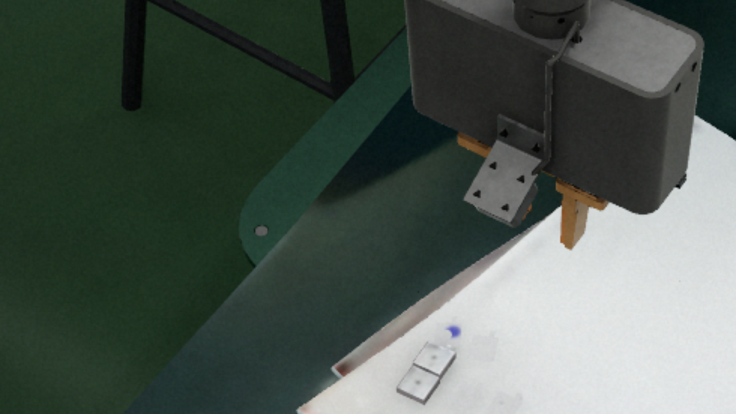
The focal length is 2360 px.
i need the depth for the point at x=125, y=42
Somewhere near 2.36 m.
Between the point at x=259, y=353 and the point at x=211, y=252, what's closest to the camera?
Should be the point at x=259, y=353.
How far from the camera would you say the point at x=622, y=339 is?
Approximately 1.24 m.
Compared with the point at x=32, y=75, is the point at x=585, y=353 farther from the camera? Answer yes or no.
no
